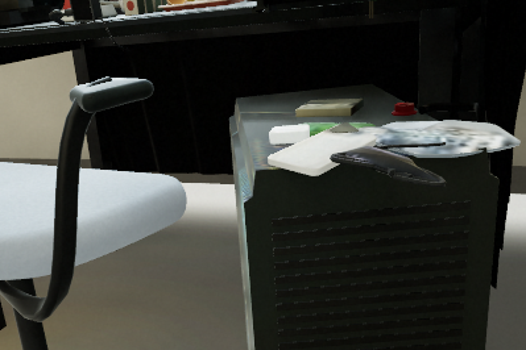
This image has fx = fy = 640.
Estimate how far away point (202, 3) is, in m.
1.18
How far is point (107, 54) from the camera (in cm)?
202.4
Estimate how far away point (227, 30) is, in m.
1.76
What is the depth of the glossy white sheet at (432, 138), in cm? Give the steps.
Actual span: about 15.0 cm
Edge pixels: (377, 138), (516, 138)
Apparent span = 516 - 377 = 139 px
Distance from the camera = focal length * actual span / apparent span = 640 * 15.0 / 139 = 69.1 cm
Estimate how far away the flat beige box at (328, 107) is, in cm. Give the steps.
Actual span: about 8.9 cm
Edge pixels: (298, 107), (359, 107)
Apparent span = 359 - 298 = 61 px
Distance from the camera = focal length * actual span / apparent span = 640 * 8.9 / 61 = 93.4 cm
